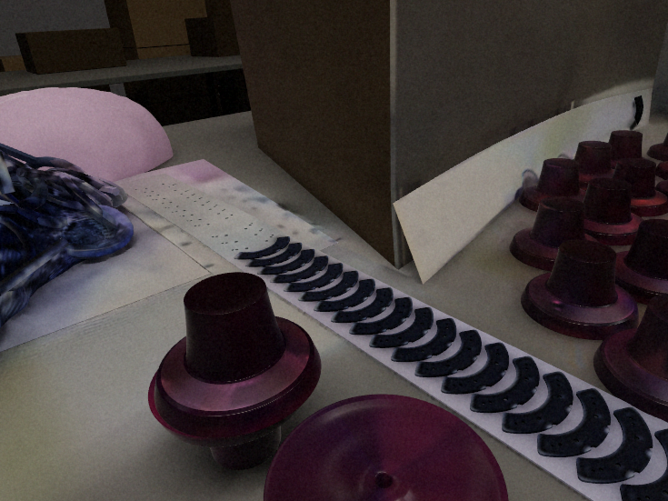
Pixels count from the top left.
(1) does the white backing strip seen at (202, 216) sit further than 47 inches away from the lens
Reply YES or NO.
Solution: NO
(2) does pixel (333, 263) sit further than 20 inches away from the lens
Reply YES or NO.
Solution: NO
(3) does pixel (577, 56) sit further than 32 inches away from the lens
Reply YES or NO.
Solution: NO
(4) does pixel (140, 378) sit further than 30 inches away from the lens
Reply YES or NO.
Solution: NO
